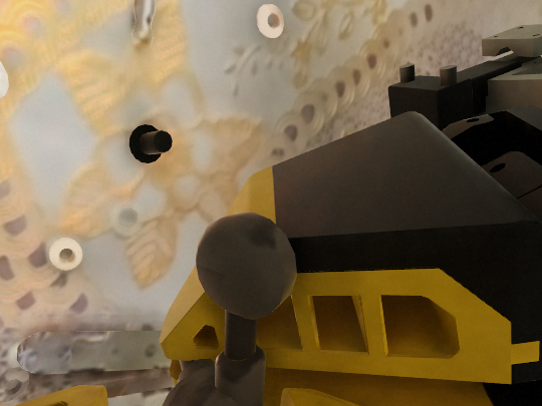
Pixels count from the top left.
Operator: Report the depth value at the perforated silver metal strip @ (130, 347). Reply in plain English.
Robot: About 19.1 centimeters from the camera.
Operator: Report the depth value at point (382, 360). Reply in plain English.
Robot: About 8.7 centimeters from the camera.
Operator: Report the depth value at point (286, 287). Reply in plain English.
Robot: About 7.3 centimeters from the camera.
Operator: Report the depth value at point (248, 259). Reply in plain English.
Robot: About 7.3 centimeters from the camera.
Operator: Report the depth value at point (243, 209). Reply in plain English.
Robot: About 10.3 centimeters from the camera.
